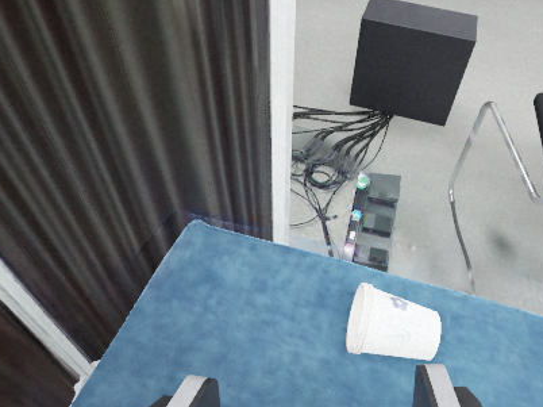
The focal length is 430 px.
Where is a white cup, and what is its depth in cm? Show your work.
Location: (411, 329)
Opposite edges: (368, 320), (440, 334)
Size in the image = sqrt((440 - 368)^2 + (334 - 320)^2) = 73 px
Physical size: about 7.9 cm
Distance = focal length * physical size / size in the image = 430 * 7.9 / 73 = 46.5 cm
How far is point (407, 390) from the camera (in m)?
0.46
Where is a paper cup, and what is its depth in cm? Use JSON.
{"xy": [351, 336], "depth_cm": 49.3}
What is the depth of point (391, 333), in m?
0.44
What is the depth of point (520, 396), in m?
0.47
